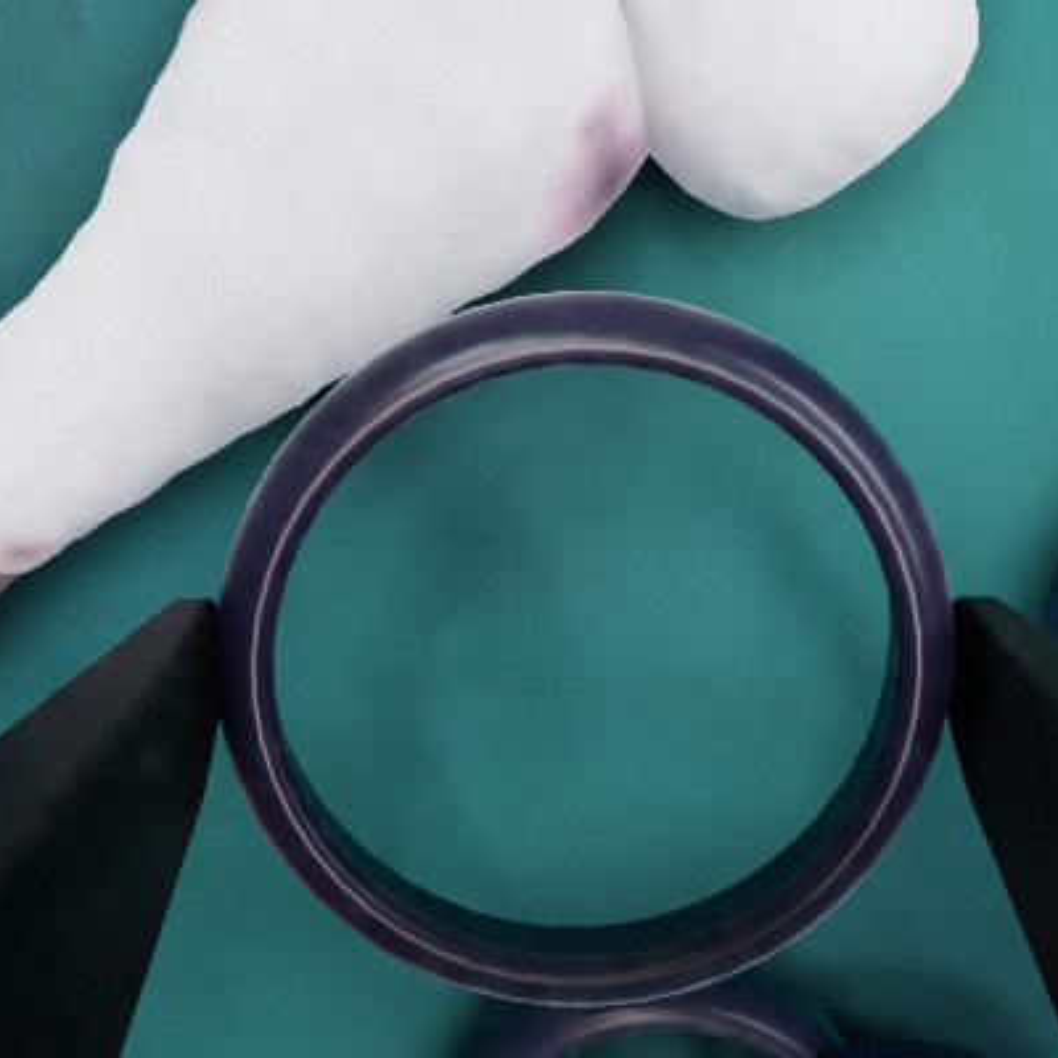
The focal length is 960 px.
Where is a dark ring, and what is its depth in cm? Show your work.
Position in the image: (919, 649)
Endpoints: (325, 906), (840, 391)
Size in pixels = √((840 - 325)² + (906 - 391)²) = 728 px
True size ≈ 7.6 cm
Distance = focal length · true size / size in pixels = 960 · 7.6 / 728 = 10.0 cm
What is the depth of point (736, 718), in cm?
16.2
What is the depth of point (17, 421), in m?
0.120
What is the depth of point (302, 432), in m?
0.097
